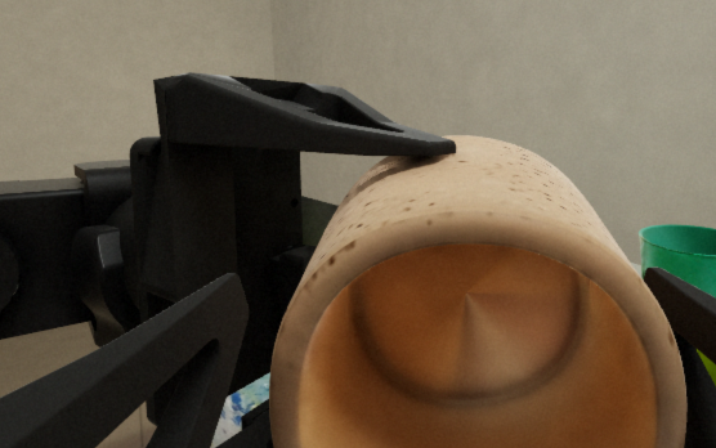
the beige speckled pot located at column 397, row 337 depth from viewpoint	15 centimeters.
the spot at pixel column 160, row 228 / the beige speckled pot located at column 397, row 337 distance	8 centimeters.
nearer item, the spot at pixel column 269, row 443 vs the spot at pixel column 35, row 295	The spot at pixel column 269, row 443.
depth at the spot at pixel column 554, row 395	13 centimeters.
